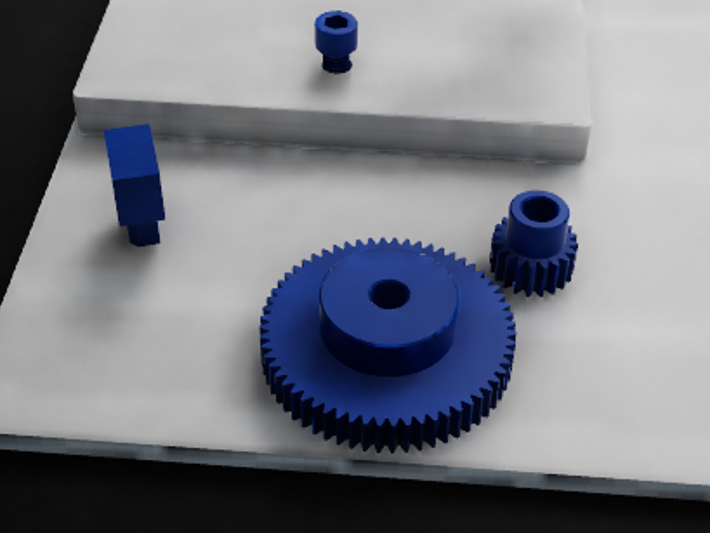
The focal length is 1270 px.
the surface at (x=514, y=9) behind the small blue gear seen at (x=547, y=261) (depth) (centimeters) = 7.7
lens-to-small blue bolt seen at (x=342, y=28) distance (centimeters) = 36.6
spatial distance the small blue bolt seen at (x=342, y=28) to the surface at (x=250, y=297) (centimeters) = 8.9
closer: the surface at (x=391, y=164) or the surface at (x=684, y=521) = surface at (x=684, y=521)
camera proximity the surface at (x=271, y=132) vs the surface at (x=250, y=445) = surface at (x=250, y=445)
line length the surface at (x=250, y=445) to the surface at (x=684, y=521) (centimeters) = 10.1
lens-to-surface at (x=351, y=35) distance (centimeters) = 36.7
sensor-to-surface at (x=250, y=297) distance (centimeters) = 32.8
